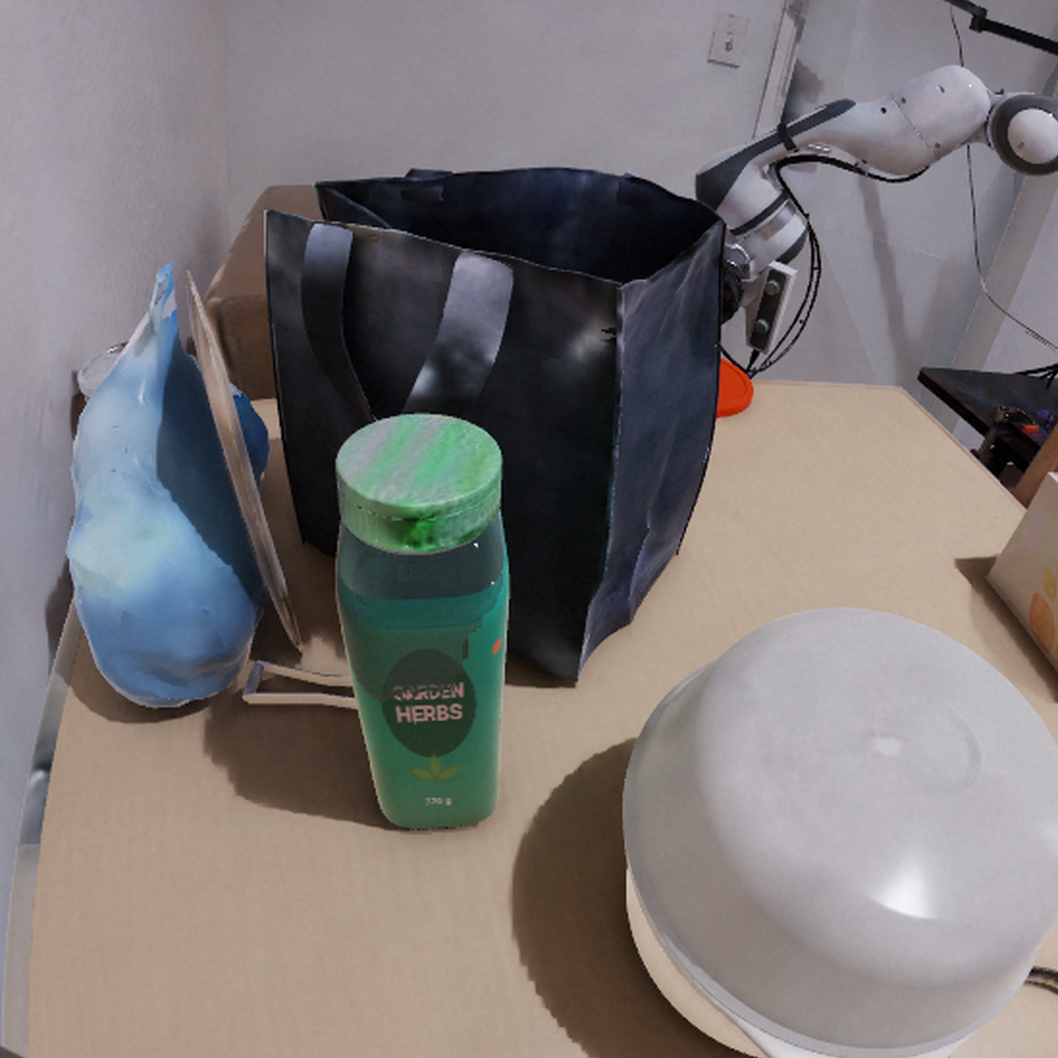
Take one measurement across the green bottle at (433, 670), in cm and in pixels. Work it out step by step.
Physical span: about 6.0 cm
Opposite edges: (350, 675), (504, 667)
Span in pixels = sqrt((504 - 350)^2 + (675 - 667)^2) = 154 px
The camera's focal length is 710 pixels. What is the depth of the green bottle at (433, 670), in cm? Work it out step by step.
Depth = focal length * physical span / span in pixels = 710 * 6.0 / 154 = 27.7 cm
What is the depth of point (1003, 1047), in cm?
28.9
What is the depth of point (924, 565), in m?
0.574
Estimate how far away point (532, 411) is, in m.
0.308
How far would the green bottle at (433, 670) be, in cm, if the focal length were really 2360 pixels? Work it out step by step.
Depth = focal length * physical span / span in pixels = 2360 * 6.0 / 154 = 91.9 cm
